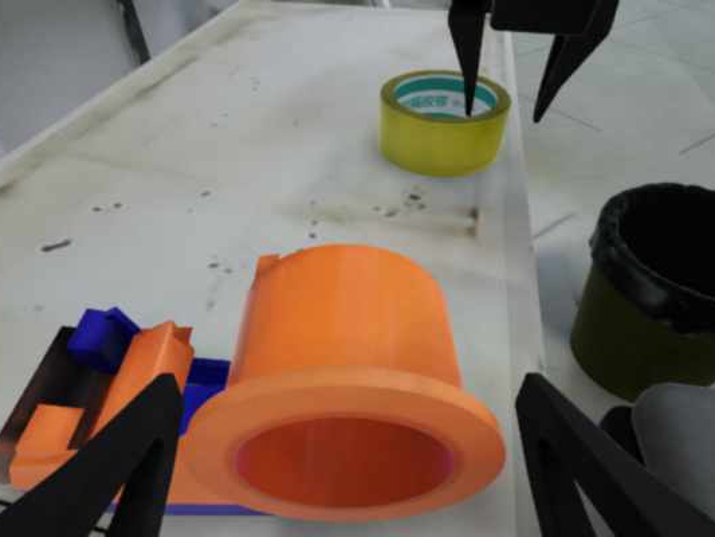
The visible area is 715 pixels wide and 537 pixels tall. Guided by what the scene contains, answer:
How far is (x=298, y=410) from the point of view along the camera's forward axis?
4.10 inches

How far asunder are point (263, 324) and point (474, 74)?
24.6 centimetres

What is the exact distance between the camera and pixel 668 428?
52.3 centimetres

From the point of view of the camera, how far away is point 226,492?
0.139 meters

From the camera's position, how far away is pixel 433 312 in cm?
13.8

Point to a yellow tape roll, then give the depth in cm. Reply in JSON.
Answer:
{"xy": [423, 130], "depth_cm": 31.0}

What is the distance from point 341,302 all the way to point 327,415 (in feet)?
0.102

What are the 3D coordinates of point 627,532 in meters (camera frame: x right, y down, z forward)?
(0.045, 0.044, 0.076)

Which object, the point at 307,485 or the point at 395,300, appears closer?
the point at 395,300

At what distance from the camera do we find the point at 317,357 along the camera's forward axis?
0.112 meters

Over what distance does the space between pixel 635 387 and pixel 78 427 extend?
79.0 centimetres

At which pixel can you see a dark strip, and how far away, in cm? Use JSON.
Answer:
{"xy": [128, 23], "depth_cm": 64.6}

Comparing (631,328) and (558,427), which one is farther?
(631,328)

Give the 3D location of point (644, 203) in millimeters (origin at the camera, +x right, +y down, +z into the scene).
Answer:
(456, -103, 730)

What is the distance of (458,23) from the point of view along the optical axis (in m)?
0.270

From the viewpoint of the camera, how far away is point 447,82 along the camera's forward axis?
0.368 metres

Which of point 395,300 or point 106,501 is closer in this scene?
point 106,501

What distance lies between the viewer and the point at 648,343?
646mm

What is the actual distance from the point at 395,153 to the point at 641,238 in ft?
2.046
